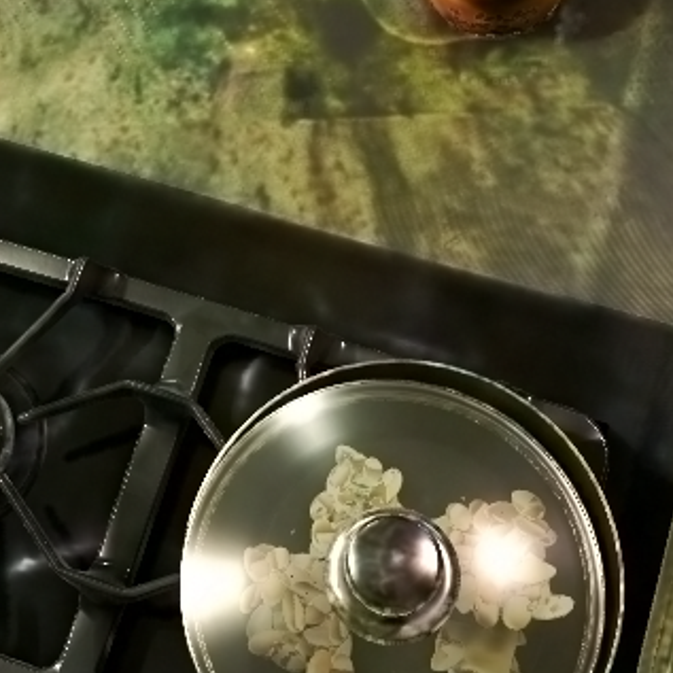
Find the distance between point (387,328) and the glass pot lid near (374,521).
193mm.

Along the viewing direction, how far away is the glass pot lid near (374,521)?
662mm.

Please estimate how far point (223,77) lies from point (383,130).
102mm.

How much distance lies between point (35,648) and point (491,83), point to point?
406mm.

